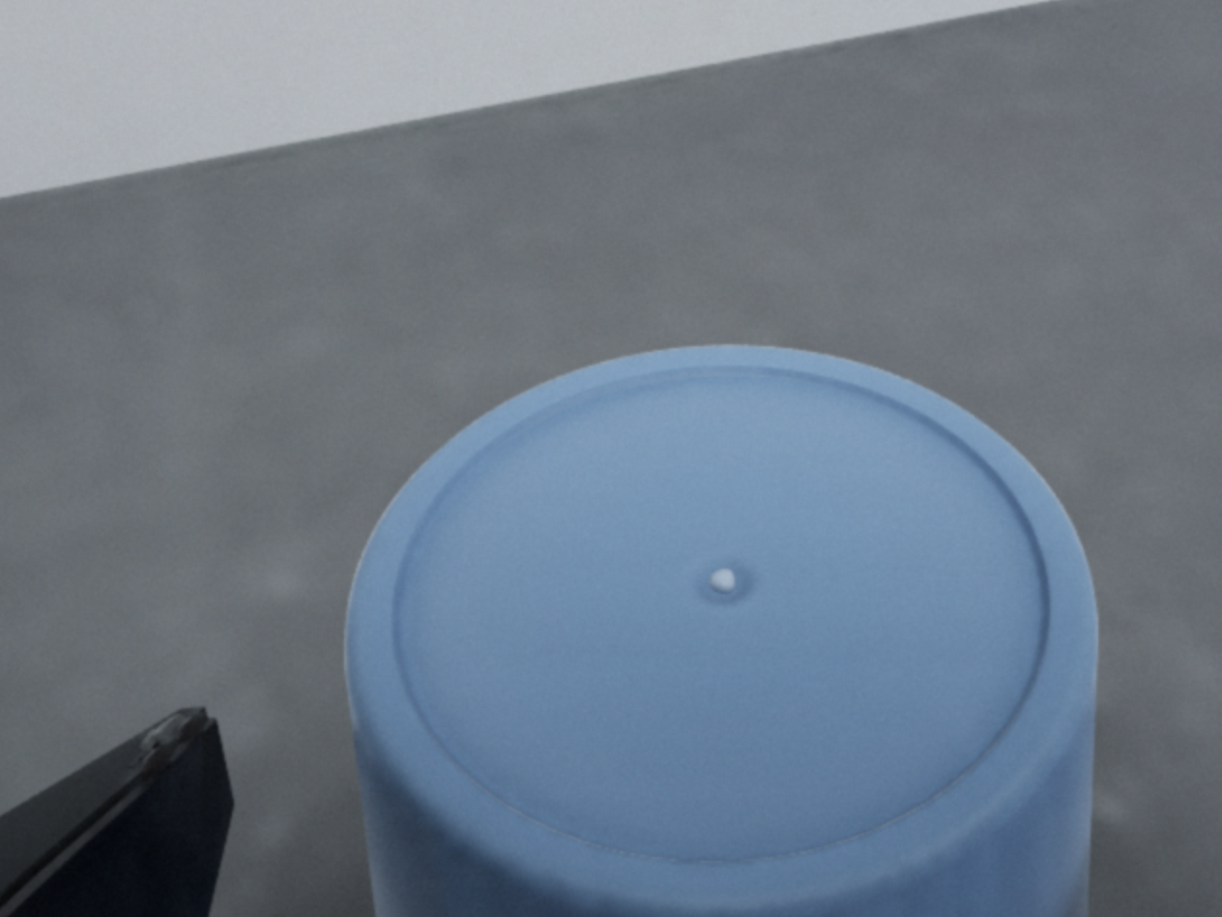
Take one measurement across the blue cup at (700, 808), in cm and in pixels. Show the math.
Real size ≈ 5.3 cm
Edge pixels: (362, 808), (1092, 808)
Size in pixels = 1092 − 362 = 730 px
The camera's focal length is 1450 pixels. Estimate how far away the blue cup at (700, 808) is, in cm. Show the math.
Distance from the camera = focal length × real size ÷ size in pixels = 1450 × 5.3 ÷ 730 = 10.5 cm
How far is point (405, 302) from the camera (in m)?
0.371
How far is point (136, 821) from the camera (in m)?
0.107
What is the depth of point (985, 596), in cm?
10.9
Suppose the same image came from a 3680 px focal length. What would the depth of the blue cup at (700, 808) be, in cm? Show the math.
Distance from the camera = focal length × real size ÷ size in pixels = 3680 × 5.3 ÷ 730 = 26.7 cm
